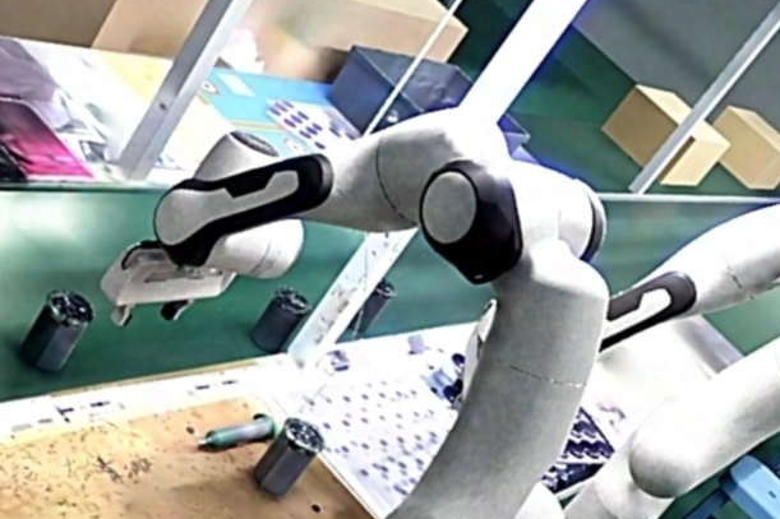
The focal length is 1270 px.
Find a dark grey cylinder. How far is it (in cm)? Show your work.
Position in the image: (61, 320)
Opposite edges: (37, 369), (77, 294)
Size in pixels = √((77 - 37)² + (369 - 294)²) = 85 px
Real size ≈ 11.3 cm
Distance = focal length · real size / size in pixels = 1270 · 11.3 / 85 = 168.8 cm
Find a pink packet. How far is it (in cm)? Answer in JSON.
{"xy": [21, 133], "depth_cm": 208.0}
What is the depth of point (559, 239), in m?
1.24
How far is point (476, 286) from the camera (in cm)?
284.9
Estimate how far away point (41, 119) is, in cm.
216.2
